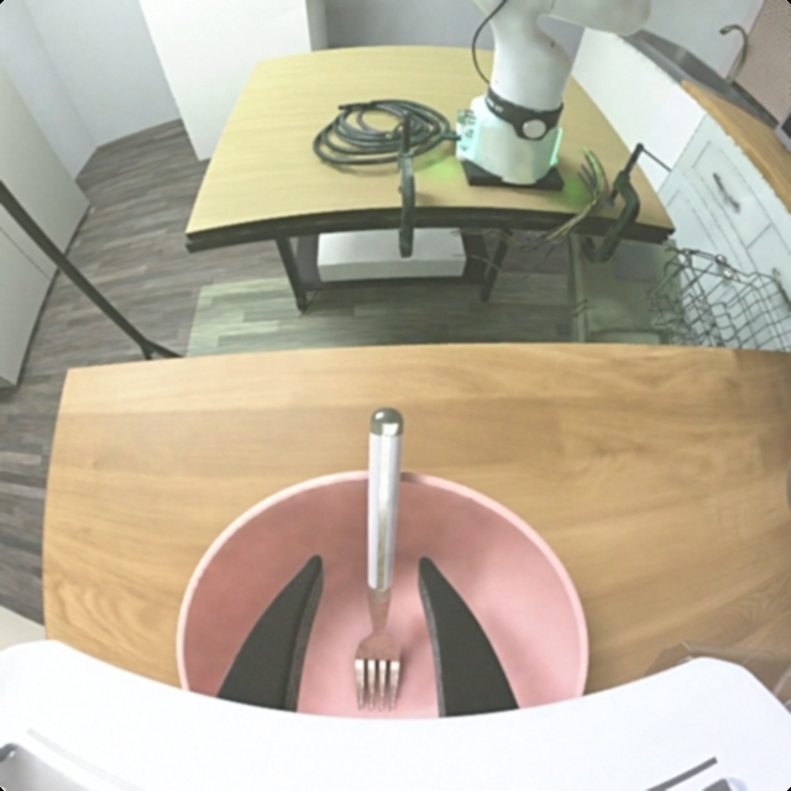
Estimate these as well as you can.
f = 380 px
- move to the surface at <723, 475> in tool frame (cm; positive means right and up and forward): 31.3, 0.6, 8.6
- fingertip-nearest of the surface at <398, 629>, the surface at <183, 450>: surface at <398, 629>
